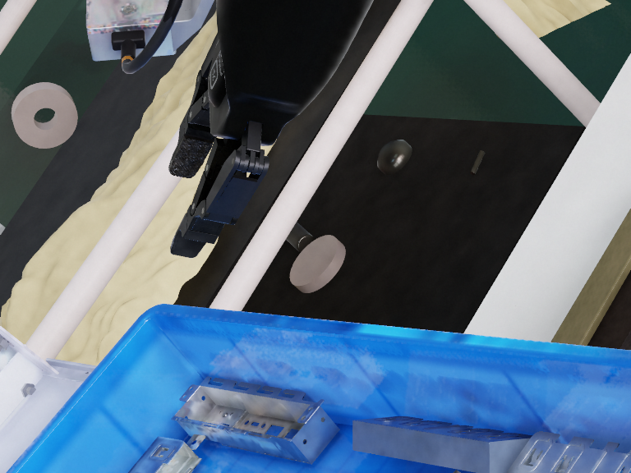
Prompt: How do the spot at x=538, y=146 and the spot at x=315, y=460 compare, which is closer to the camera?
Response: spot at x=315, y=460

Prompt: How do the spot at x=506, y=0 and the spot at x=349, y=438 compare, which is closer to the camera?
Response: spot at x=349, y=438

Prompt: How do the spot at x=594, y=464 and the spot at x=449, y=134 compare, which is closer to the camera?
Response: spot at x=594, y=464

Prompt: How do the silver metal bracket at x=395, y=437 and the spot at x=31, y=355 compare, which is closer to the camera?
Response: silver metal bracket at x=395, y=437

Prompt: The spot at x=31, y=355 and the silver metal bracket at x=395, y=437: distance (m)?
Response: 0.46

